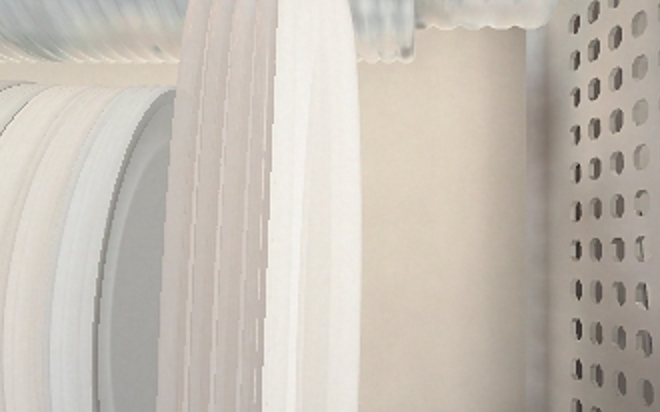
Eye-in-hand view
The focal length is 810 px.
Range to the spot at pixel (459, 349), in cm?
28.0 cm

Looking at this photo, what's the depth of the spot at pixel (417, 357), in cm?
28.2 cm

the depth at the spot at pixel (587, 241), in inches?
9.7 in

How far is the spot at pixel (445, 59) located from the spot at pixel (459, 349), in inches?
4.0 in

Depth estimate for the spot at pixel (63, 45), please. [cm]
22.3 cm

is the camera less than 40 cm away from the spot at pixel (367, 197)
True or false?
true

